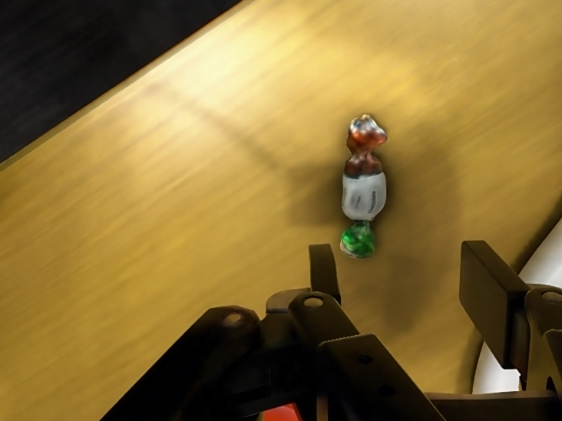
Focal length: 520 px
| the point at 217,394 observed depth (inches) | 4.8 |
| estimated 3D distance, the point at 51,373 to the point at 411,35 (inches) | 9.5 |
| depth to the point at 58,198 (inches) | 9.7 |
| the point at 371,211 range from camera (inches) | 9.1 |
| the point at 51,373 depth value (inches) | 10.9 |
